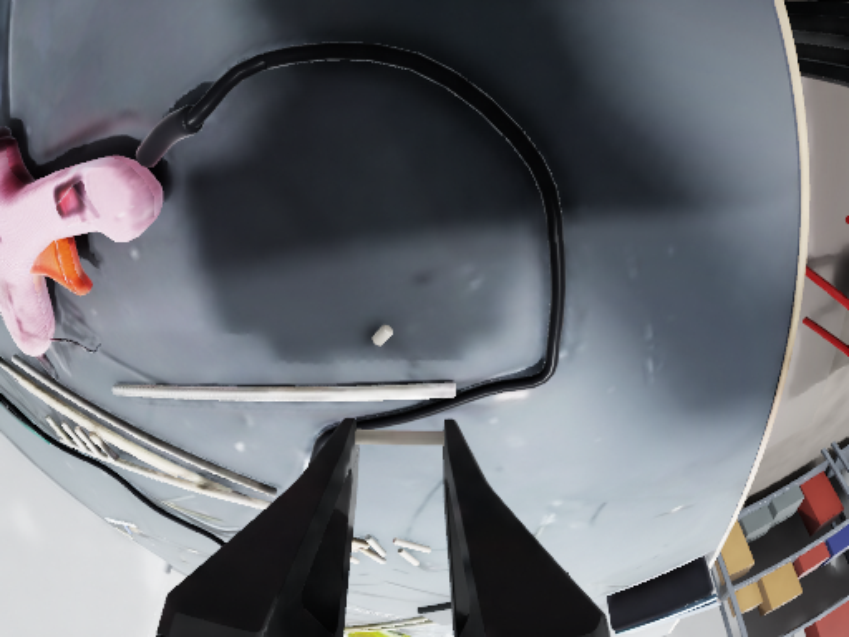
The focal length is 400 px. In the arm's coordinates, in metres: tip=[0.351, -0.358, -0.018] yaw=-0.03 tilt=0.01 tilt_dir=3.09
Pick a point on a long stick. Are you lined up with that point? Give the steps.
Long stick: pixel (388, 392)
Going straight down, the gripper lands at: (405, 357)
Error right in the picture ≈ -0.007 m
Error up in the picture ≈ -0.013 m
Picture right, in the arm's axes = (cos(yaw), sin(yaw)) = (cos(-0.03), sin(-0.03)) = (1.000, -0.030)
Picture up, in the arm's axes = (-sin(yaw), cos(yaw)) = (0.030, 1.000)
Move = error right × picture right + error up × picture up = -0.007 × (1.000, -0.030) + (-0.013) × (0.030, 1.000) = (-0.007, -0.013) m
New position = tip + move = (0.351, -0.358) + (-0.007, -0.013) = (0.344, -0.371) m
Length of the move = √((-0.007)² + (-0.013)²) = 0.015 m
Lined up (within 0.02 m)? 0.015 < 0.02, so yes
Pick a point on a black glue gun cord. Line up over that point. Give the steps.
Black glue gun cord: pixel (161, 131)
Going straight down, the gripper lands at: (405, 357)
Error right in the picture ≈ -0.062 m
Error up in the picture ≈ 0.090 m
Picture right, in the arm's axes = (cos(yaw), sin(yaw)) = (cos(-0.03), sin(-0.03)) = (1.000, -0.030)
Picture up, in the arm's axes = (-sin(yaw), cos(yaw)) = (0.030, 1.000)
Move = error right × picture right + error up × picture up = -0.062 × (1.000, -0.030) + 0.090 × (0.030, 1.000) = (-0.059, 0.092) m
New position = tip + move = (0.351, -0.358) + (-0.059, 0.092) = (0.292, -0.266) m
Length of the move = √((-0.059)² + 0.092²) = 0.109 m
Already lined up (within 0.02 m)? 0.109 ≥ 0.02, so no
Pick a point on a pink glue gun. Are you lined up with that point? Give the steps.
Pink glue gun: pixel (45, 223)
Going straight down, the gripper lands at: (405, 357)
Error right in the picture ≈ -0.117 m
Error up in the picture ≈ 0.073 m
Picture right, in the arm's axes = (cos(yaw), sin(yaw)) = (cos(-0.03), sin(-0.03)) = (1.000, -0.030)
Picture up, in the arm's axes = (-sin(yaw), cos(yaw)) = (0.030, 1.000)
Move = error right × picture right + error up × picture up = -0.117 × (1.000, -0.030) + 0.073 × (0.030, 1.000) = (-0.115, 0.077) m
New position = tip + move = (0.351, -0.358) + (-0.115, 0.077) = (0.236, -0.281) m
Length of the move = √((-0.115)² + 0.077²) = 0.138 m
Lined up (within 0.02 m)? 0.138 ≥ 0.02, so no
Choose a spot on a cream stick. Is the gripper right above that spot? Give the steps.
Cream stick: pixel (65, 440)
Going straight down, the gripper lands at: (405, 357)
Error right in the picture ≈ -0.249 m
Error up in the picture ≈ -0.086 m
Picture right, in the arm's axes = (cos(yaw), sin(yaw)) = (cos(-0.03), sin(-0.03)) = (1.000, -0.030)
Picture up, in the arm's axes = (-sin(yaw), cos(yaw)) = (0.030, 1.000)
Move = error right × picture right + error up × picture up = -0.249 × (1.000, -0.030) + (-0.086) × (0.030, 1.000) = (-0.252, -0.079) m
New position = tip + move = (0.351, -0.358) + (-0.252, -0.079) = (0.099, -0.437) m
Length of the move = √((-0.252)² + (-0.079)²) = 0.264 m
Lined up (within 0.02 m)? 0.264 ≥ 0.02, so no
